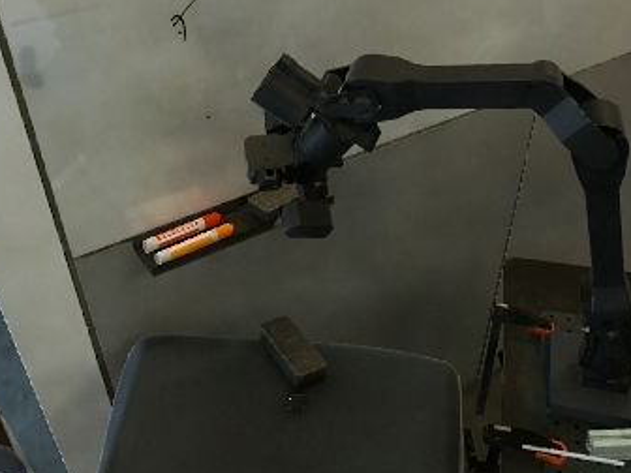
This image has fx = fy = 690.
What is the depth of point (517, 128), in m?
1.393
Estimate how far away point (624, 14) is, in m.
1.384
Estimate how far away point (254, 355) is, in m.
1.049
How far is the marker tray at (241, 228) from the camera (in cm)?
104.9
